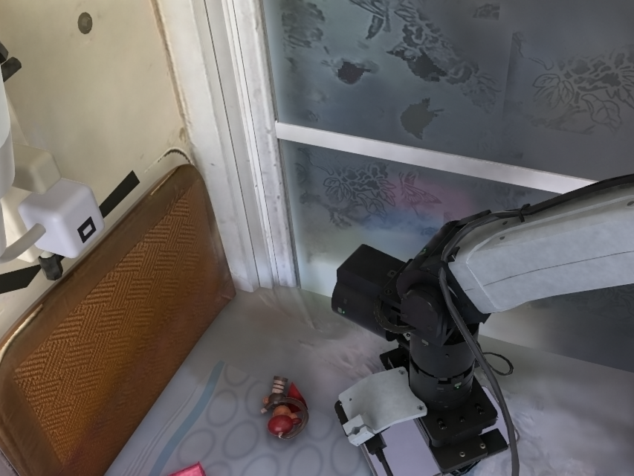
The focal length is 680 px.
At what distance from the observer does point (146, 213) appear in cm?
69.2

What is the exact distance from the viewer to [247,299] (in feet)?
3.008

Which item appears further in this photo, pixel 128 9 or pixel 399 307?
pixel 128 9

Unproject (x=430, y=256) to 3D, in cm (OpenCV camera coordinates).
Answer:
(8.4, 1.4, 50.7)

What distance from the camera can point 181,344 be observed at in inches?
32.23

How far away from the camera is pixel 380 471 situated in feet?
2.299

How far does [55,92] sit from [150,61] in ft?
0.440

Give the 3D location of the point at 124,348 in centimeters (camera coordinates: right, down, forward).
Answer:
(-20.2, 11.6, 71.0)

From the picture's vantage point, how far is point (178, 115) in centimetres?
75.6

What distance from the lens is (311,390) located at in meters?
0.789

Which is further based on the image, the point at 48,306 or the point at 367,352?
the point at 367,352

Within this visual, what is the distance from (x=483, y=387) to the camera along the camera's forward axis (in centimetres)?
75.2

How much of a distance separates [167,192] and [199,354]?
22.8cm

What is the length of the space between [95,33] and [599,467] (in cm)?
64.4

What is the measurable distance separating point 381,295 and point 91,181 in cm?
30.0

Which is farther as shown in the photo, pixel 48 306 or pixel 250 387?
pixel 250 387

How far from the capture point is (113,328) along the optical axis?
2.243 ft
